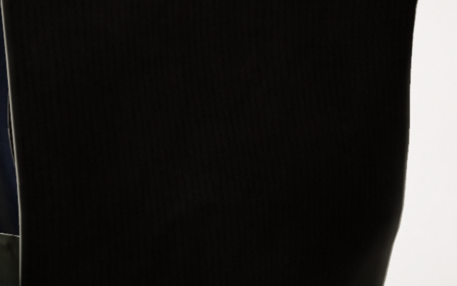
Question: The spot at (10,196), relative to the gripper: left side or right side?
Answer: left

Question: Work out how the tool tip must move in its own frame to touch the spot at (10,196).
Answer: 5.8 cm to the left, 2.2 cm down, 3.8 cm forward

